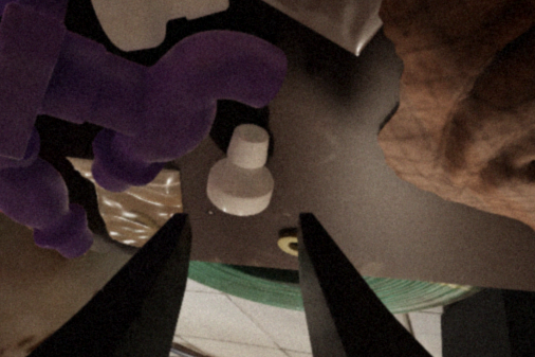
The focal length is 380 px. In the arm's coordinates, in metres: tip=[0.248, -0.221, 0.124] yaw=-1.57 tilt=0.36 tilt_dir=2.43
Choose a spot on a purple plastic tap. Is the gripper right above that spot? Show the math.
Purple plastic tap: pixel (36, 191)
Where the gripper would land: (266, 157)
Gap right in the image ~ -0.094 m
Gap up in the image ~ -0.026 m
Image right, in the arm's axes = (cos(yaw), sin(yaw)) = (cos(-1.57), sin(-1.57)) = (0.001, -1.000)
Image up, in the arm's axes = (-sin(yaw), cos(yaw)) = (1.000, 0.001)
Move = gap right * image right + gap up * image up = -0.094 * (0.001, -1.000) + (-0.026) * (1.000, 0.001) = (-0.026, 0.094) m
New position = tip + move = (0.248, -0.221) + (-0.026, 0.094) = (0.222, -0.127) m
Length of the move = sqrt((-0.026)**2 + 0.094**2) = 0.098 m
Lined up (within 0.02 m)? 0.098 >= 0.02, so no
